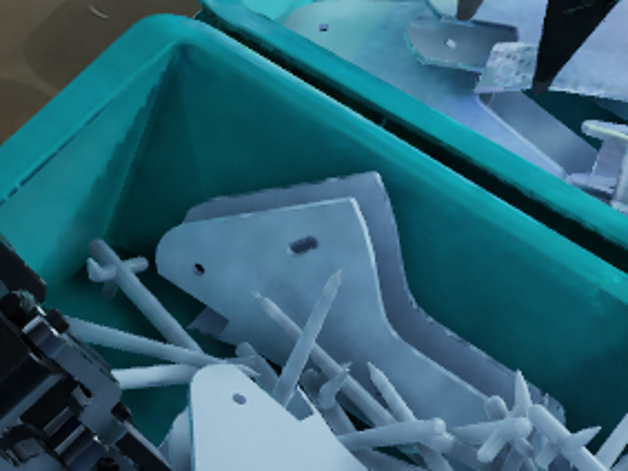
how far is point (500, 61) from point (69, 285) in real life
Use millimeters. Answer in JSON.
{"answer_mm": 162}

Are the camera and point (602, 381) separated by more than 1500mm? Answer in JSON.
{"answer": false}

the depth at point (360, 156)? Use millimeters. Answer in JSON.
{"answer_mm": 1072}

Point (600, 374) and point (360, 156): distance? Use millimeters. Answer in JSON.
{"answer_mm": 96}

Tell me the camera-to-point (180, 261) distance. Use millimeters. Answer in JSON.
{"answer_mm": 1089}

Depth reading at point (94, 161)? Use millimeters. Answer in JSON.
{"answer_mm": 1056}

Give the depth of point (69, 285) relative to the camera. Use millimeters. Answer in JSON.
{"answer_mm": 1096}

